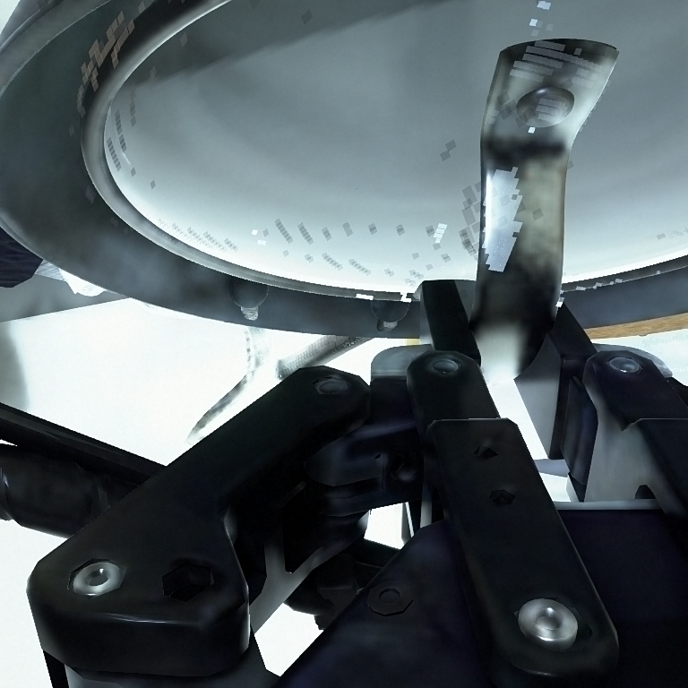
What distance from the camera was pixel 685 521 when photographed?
8.7 cm

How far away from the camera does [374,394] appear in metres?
0.126

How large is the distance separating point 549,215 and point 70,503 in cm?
9.2

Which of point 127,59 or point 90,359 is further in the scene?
point 90,359

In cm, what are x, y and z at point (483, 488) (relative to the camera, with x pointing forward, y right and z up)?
(8.9, 1.6, -1.7)

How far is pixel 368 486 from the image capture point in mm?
125

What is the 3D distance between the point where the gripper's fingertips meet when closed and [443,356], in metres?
0.046

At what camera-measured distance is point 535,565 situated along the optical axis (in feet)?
0.256

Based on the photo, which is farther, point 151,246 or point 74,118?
point 151,246

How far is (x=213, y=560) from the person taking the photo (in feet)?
0.276

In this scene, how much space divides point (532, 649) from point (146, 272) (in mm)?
177

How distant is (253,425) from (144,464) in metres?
0.035

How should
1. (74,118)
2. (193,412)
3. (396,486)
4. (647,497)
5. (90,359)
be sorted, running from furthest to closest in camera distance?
(90,359), (193,412), (74,118), (396,486), (647,497)

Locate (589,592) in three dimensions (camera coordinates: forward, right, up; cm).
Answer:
(7.5, 2.4, -2.4)

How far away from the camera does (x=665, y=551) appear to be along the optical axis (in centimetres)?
9.0

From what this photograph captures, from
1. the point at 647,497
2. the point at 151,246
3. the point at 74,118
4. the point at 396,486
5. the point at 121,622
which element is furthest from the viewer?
the point at 151,246

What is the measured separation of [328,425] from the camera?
11.1 centimetres

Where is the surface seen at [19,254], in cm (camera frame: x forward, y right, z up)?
(86.7, -36.2, 9.9)

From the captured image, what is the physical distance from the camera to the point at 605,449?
0.116 meters

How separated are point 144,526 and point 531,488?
0.146 ft

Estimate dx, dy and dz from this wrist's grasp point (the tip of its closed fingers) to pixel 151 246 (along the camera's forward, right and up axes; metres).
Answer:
(0.052, -0.085, 0.023)

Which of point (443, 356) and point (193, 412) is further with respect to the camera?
point (193, 412)

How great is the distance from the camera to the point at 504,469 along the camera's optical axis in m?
0.092

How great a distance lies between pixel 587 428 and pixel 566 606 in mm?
57

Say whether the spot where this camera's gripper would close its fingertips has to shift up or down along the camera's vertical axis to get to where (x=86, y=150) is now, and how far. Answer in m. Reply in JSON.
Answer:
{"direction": "up", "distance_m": 0.033}

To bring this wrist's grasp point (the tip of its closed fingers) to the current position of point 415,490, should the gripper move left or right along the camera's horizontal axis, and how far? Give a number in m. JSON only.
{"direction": "left", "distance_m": 0.018}

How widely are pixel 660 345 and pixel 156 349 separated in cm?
69.8
